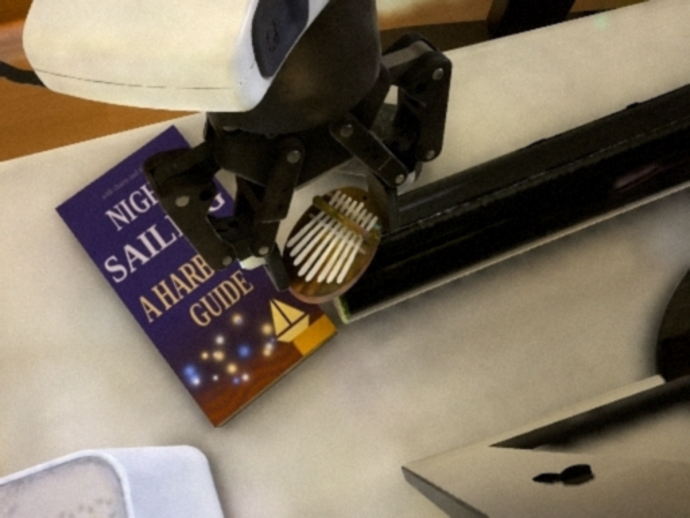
Between pixel <527, 298> and pixel <241, 124>, the one that comes first in depth is pixel <241, 124>.
The photo places pixel <434, 167> at a depth of 50.0 cm.
The distance from the camera to pixel <497, 364> is 46.6 cm.
The photo places pixel <113, 393> at a depth of 46.1 cm.
The depth of pixel <286, 300> is 45.2 cm.
